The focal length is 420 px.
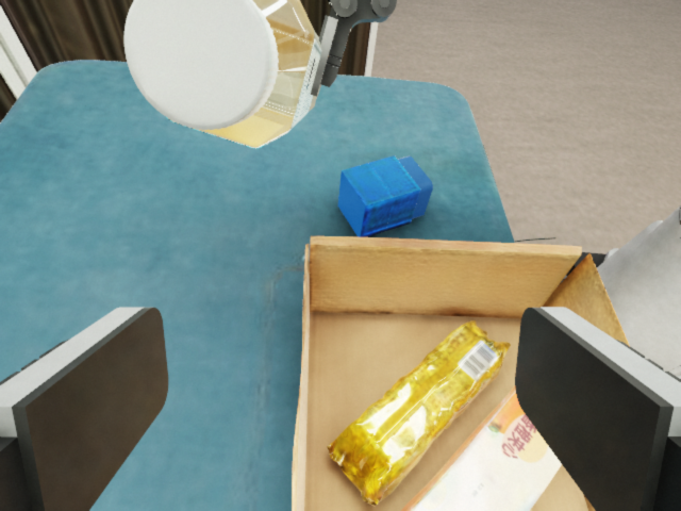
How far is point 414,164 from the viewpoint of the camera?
0.52m

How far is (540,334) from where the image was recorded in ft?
0.26

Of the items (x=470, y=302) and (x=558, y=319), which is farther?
(x=470, y=302)

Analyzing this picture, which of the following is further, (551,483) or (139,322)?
(551,483)

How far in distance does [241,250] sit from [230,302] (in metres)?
0.07

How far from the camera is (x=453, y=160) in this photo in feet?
2.04

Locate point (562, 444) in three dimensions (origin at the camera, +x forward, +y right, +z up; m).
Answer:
(0.071, 0.037, -0.032)

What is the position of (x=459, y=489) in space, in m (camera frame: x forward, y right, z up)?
(0.279, 0.079, -0.155)

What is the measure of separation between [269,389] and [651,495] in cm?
37.8

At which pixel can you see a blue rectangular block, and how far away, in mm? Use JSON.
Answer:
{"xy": [389, 192], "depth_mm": 484}

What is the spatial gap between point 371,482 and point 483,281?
0.685ft

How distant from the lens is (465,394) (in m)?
0.35

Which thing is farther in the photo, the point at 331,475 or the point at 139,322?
the point at 331,475

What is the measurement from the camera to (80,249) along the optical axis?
1.576 feet

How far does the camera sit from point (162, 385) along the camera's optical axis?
0.09 metres

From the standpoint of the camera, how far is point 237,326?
43.8cm

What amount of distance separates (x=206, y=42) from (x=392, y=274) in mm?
304

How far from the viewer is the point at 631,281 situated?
15.93 inches

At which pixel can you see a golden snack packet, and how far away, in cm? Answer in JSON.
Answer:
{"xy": [378, 460], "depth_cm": 32.6}
